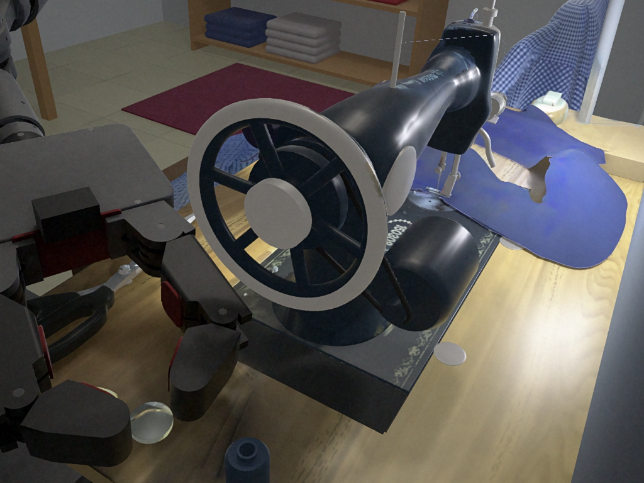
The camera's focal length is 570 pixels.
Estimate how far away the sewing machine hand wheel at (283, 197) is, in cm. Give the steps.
Physical size ≈ 13.5 cm
Edges: (214, 113), (362, 291)
Size in the image = √((362 − 214)² + (291 − 113)²) = 231 px
Depth = focal length × physical size / size in the image = 570 × 13.5 / 231 = 33.3 cm
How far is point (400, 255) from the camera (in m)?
0.387
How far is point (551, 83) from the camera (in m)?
1.127
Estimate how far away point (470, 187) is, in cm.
66.7
